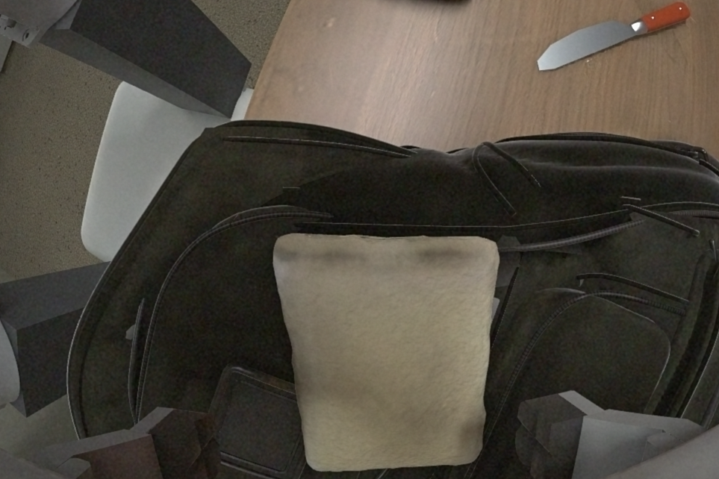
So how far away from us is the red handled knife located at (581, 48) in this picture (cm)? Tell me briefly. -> Looks like 24.6 cm.
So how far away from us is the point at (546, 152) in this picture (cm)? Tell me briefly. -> Looks like 16.0 cm.
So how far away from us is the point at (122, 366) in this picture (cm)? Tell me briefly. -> Looks like 13.2 cm.
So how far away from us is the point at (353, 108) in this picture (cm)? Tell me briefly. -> Looks like 26.0 cm.
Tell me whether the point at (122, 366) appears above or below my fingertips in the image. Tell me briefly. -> The point at (122, 366) appears above the fingertips in the image.
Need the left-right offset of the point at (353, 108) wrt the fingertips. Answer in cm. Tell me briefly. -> I'd say 0.5 cm to the left.
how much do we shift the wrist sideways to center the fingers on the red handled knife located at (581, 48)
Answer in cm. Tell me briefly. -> Best guess: 18.0 cm to the right.
